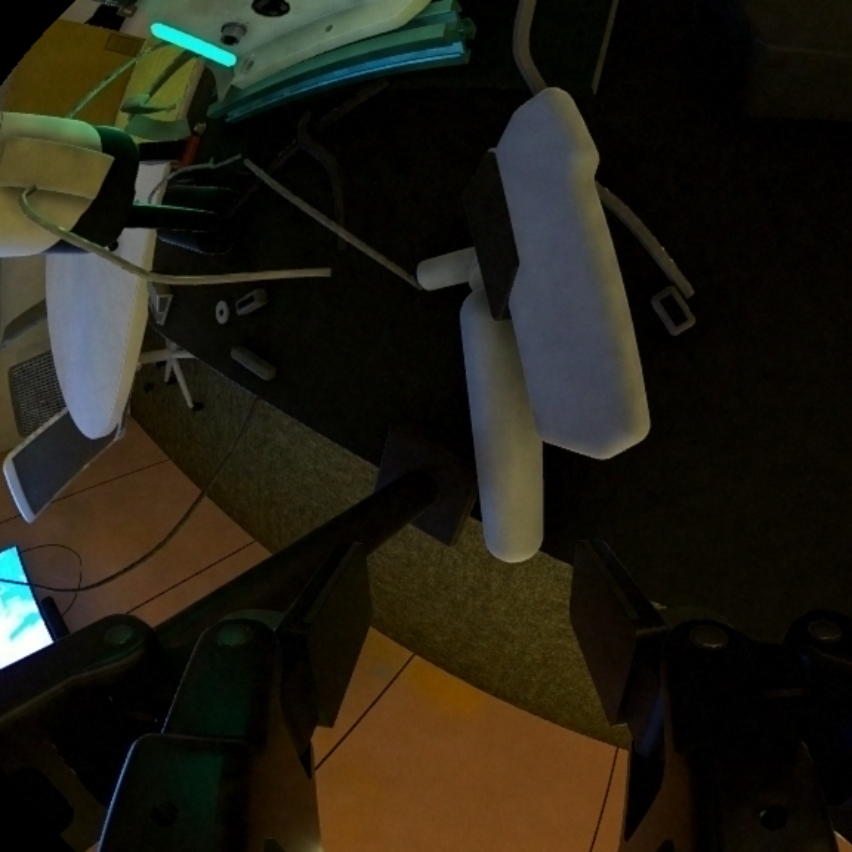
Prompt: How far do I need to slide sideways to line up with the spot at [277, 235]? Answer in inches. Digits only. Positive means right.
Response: -5.4

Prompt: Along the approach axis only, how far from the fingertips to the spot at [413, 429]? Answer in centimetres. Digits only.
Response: 13.4

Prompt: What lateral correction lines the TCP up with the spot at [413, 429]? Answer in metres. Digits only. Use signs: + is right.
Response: -0.032

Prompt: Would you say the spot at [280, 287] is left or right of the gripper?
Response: left

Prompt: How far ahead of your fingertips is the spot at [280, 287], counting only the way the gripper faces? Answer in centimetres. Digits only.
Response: 17.4

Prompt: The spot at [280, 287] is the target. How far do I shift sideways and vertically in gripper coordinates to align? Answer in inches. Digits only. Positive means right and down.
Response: [-5.3, -4.3]

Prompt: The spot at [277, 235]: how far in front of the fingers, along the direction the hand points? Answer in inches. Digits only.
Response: 6.7

